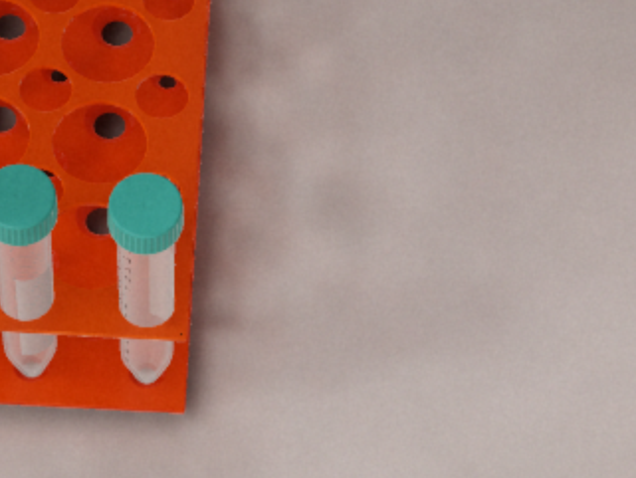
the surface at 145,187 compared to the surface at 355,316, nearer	surface at 145,187
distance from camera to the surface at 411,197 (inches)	35.6
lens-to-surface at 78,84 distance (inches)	33.5
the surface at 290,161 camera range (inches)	35.7
